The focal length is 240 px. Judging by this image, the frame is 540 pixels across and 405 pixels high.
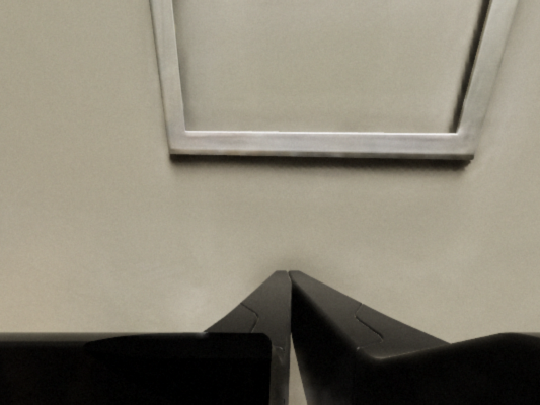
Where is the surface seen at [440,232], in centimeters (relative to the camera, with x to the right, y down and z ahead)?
(5.3, 0.9, 7.6)

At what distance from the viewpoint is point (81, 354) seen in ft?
0.042

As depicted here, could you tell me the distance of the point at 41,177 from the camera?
0.082 m

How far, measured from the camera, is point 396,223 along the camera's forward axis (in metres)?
0.077

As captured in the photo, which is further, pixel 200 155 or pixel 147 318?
pixel 147 318

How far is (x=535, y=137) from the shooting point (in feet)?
0.214

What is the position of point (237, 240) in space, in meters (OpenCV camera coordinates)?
(-0.011, 0.013, 0.084)

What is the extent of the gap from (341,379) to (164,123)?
0.076 metres

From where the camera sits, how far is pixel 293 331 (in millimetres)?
70

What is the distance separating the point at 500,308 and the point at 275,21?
11.5cm

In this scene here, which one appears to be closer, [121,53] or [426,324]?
[121,53]

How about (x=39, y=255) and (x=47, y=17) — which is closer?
(x=47, y=17)

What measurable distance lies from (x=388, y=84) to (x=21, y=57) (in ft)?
0.345

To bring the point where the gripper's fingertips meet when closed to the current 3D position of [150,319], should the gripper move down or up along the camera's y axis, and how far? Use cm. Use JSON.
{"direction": "down", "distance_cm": 1.9}

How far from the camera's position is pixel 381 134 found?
6.6 centimetres

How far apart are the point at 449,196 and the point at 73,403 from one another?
0.289 feet

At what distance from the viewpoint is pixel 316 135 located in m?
0.067

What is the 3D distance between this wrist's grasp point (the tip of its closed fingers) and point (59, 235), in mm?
88

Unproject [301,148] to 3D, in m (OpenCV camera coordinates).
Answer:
(0.009, -0.016, 0.069)

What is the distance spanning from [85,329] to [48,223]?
0.171 ft

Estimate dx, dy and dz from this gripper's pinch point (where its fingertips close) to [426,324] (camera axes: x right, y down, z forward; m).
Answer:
(0.051, 0.014, 0.003)

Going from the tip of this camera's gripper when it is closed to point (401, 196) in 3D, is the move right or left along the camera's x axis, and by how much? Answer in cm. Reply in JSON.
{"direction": "right", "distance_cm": 3.4}

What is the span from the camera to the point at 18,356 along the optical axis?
0.042 feet

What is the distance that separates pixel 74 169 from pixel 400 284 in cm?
11.8

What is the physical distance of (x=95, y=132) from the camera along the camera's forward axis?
0.075 metres
